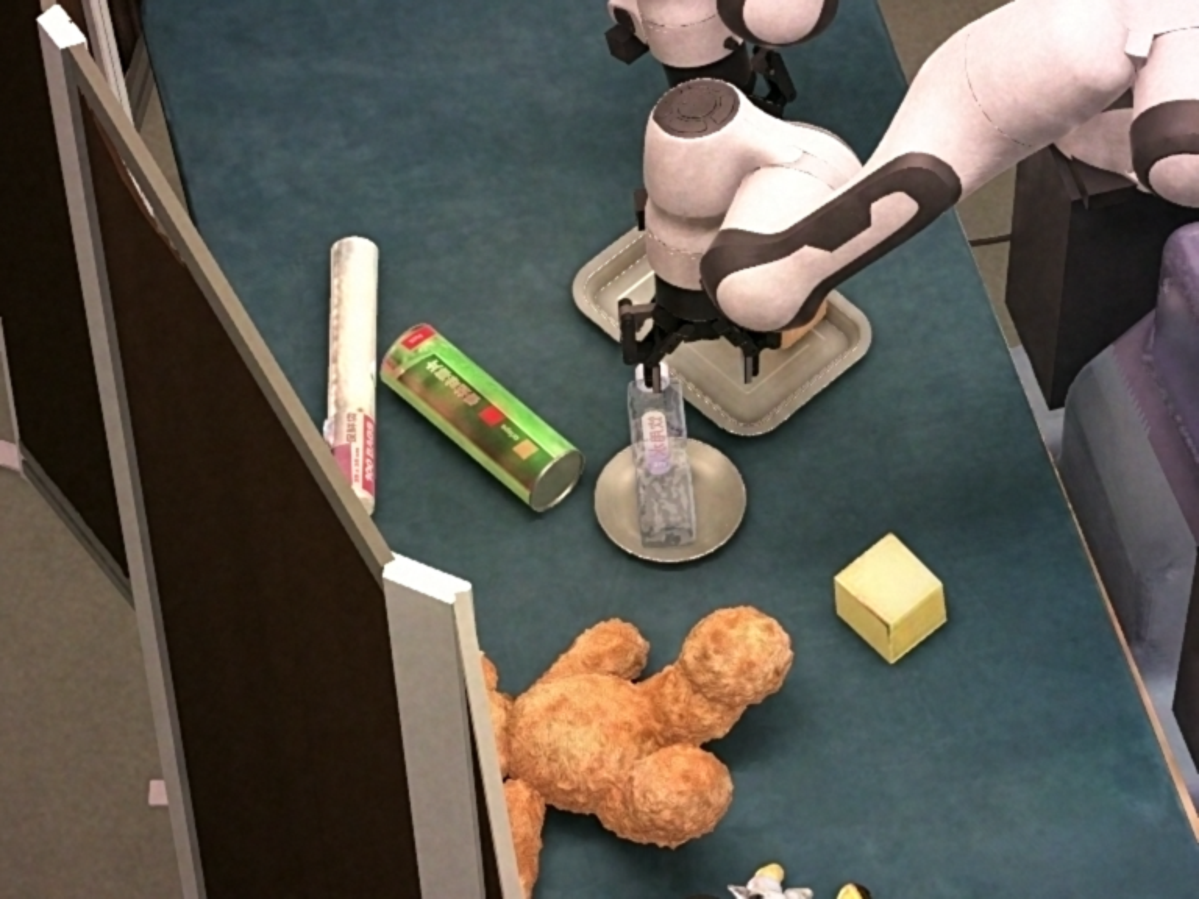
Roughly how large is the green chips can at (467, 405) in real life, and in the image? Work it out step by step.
Physical size ≈ 20.4 cm
Edges: (395, 344), (570, 491)
Apparent size = √((570 − 395)² + (491 − 344)²) = 229 px
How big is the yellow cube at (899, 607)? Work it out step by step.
Physical size ≈ 9.3 cm
Edges: (853, 562), (927, 635)
Apparent size = √((927 − 853)² + (635 − 562)²) = 104 px
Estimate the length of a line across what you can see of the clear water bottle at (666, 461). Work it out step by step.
Physical size ≈ 4.8 cm
Edges: (635, 465), (690, 459)
Apparent size = √((690 − 635)² + (465 − 459)²) = 55 px
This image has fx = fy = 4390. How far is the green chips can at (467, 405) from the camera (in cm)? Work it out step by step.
Depth = focal length × physical size ÷ apparent size = 4390 × 20.4 ÷ 229 = 391.1 cm
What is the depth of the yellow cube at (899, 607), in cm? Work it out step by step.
Depth = focal length × physical size ÷ apparent size = 4390 × 9.3 ÷ 104 = 392.6 cm
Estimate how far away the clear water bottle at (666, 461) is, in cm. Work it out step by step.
Depth = focal length × physical size ÷ apparent size = 4390 × 4.8 ÷ 55 = 383.1 cm
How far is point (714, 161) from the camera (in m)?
3.502
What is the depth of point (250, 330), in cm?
271.2
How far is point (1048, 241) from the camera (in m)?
4.170
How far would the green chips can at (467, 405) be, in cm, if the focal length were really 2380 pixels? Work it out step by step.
Depth = focal length × physical size ÷ apparent size = 2380 × 20.4 ÷ 229 = 212.0 cm
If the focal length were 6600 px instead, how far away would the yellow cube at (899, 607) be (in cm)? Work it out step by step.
Depth = focal length × physical size ÷ apparent size = 6600 × 9.3 ÷ 104 = 590.2 cm
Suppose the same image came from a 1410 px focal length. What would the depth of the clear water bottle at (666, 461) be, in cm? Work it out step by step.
Depth = focal length × physical size ÷ apparent size = 1410 × 4.8 ÷ 55 = 123.1 cm
